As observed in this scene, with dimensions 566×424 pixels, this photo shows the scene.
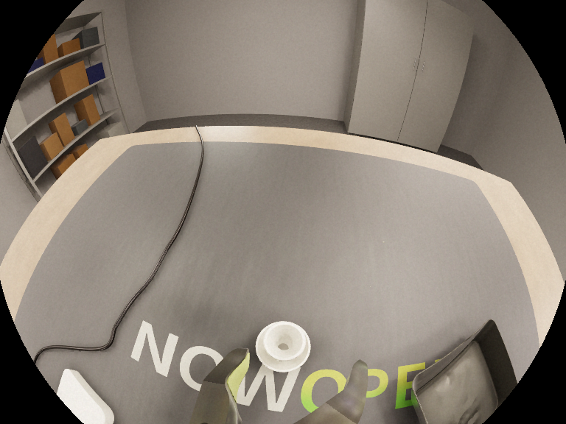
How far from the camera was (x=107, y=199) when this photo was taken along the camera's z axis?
9.49 inches

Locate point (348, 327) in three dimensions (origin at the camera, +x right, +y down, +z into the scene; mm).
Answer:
(54, 95, 141)

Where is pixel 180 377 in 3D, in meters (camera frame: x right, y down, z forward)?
(-0.081, 0.131, 0.105)

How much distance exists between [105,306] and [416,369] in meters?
0.301

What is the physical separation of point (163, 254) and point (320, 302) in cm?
16.0

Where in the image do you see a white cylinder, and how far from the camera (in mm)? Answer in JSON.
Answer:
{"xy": [282, 347], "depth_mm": 126}

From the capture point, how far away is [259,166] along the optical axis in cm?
28.7

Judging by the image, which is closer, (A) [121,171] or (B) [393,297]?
(B) [393,297]

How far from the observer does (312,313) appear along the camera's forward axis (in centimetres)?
15.0

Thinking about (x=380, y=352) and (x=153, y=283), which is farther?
(x=153, y=283)

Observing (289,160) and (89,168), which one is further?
(89,168)

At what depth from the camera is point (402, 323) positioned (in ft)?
0.451

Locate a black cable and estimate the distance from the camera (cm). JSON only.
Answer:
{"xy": [166, 249], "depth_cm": 18.3}

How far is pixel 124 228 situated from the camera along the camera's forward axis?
0.669ft

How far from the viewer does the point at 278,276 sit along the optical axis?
0.174m

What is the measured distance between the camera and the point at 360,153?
32.7cm

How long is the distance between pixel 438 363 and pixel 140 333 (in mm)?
248

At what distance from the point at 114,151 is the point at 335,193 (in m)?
0.522

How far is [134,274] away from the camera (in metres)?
0.164
